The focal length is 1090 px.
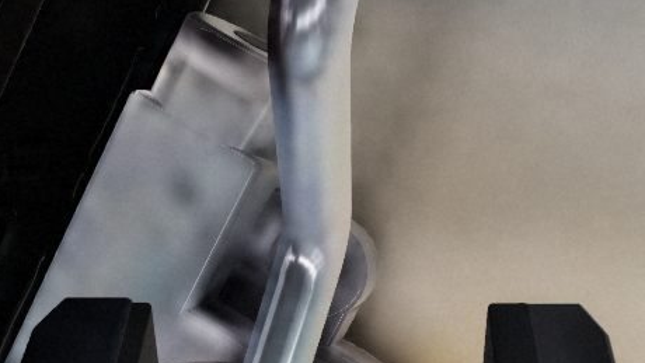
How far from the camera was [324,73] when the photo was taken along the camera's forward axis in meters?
0.130

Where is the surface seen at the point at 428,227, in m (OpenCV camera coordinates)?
(0.018, 0.008, 0.187)

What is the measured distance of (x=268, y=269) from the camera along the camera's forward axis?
0.186 meters

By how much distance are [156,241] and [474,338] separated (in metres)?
0.056

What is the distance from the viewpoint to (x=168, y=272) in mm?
179

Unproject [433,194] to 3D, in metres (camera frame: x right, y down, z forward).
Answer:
(0.019, 0.002, 0.187)

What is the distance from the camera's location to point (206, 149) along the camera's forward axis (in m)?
0.175

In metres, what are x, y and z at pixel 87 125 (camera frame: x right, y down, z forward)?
(-0.041, -0.010, 0.191)

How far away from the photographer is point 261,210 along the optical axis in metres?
0.186

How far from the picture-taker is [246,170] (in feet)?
0.570

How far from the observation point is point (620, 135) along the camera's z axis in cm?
17.7

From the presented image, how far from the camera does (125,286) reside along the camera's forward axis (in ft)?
0.595

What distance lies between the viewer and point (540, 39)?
0.590ft
